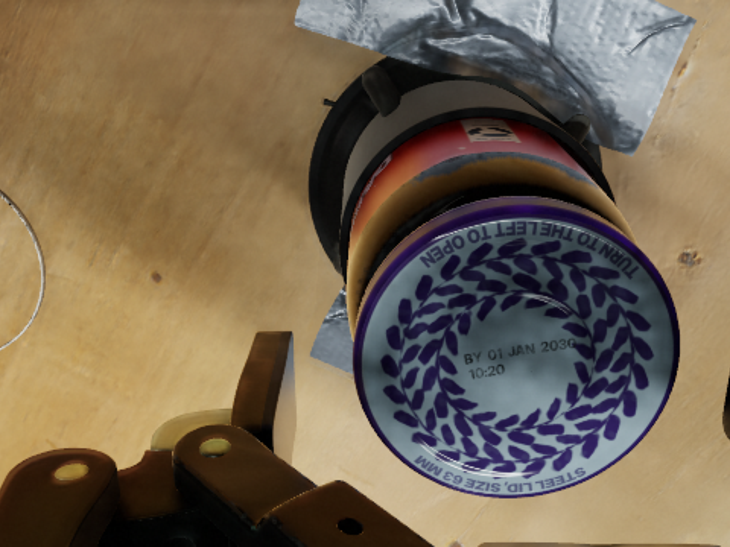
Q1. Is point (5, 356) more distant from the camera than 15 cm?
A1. yes

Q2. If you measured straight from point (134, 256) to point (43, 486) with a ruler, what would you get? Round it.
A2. 21 cm

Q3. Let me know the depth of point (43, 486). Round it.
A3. 10 cm

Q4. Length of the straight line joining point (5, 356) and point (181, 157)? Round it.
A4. 11 cm

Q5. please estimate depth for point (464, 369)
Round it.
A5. 16 cm

